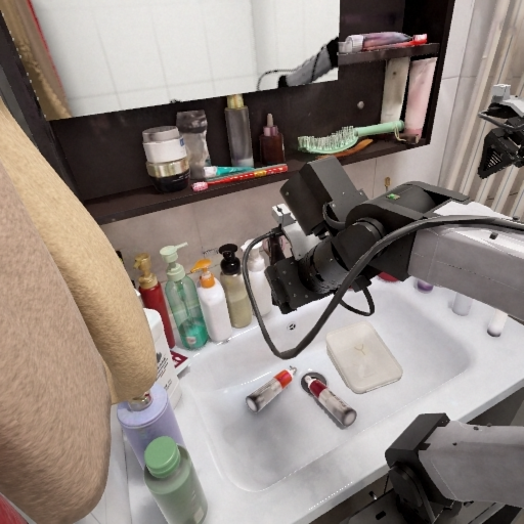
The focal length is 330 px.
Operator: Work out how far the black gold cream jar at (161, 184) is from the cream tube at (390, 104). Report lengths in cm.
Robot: It comes to 54.0 cm.
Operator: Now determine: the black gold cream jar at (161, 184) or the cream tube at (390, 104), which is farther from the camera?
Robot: Probably the cream tube.
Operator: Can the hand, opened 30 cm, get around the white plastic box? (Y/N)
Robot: Y
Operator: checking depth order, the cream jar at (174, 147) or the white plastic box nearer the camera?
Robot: The cream jar is closer to the camera.
